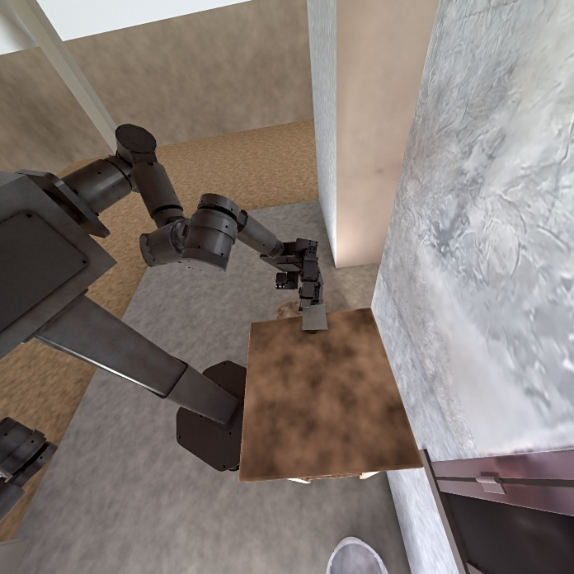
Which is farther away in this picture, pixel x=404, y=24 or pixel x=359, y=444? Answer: pixel x=404, y=24
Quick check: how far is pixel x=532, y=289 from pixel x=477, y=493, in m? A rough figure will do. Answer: 0.50
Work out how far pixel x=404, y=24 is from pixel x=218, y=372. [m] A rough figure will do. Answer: 2.24
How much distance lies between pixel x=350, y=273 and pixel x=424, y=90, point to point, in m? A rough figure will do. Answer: 2.00
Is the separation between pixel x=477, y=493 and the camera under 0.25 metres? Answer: no
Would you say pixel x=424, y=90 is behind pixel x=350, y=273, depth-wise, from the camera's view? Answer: no
